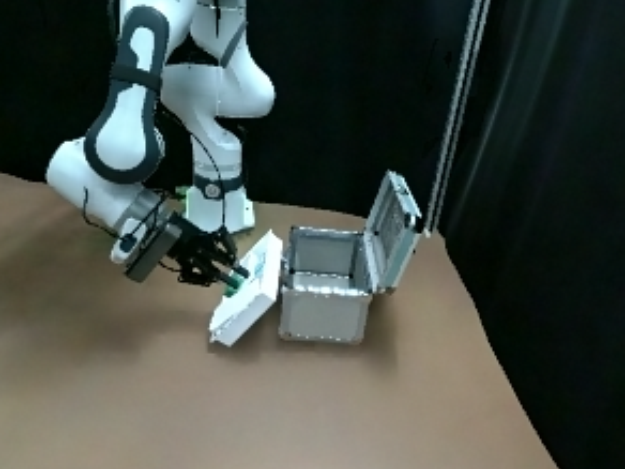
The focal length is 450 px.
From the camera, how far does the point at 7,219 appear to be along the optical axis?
118.8cm

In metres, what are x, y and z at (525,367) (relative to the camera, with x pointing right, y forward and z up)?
(0.381, 0.747, -0.232)

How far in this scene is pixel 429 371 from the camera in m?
0.81

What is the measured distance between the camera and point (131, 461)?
2.048 ft

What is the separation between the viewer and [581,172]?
0.66 metres

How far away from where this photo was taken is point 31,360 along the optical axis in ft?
2.54

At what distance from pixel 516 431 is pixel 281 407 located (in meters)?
0.38

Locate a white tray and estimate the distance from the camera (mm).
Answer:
[242, 320], 804 mm

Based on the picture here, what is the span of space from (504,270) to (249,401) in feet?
1.79

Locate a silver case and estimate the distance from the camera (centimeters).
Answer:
(394, 221), 87.5 centimeters

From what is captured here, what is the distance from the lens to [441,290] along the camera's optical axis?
1.06 metres

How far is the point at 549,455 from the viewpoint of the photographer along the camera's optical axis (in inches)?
26.01

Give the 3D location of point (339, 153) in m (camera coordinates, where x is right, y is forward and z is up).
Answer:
(0.100, 1.344, 0.239)

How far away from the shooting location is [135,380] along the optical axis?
2.465 ft
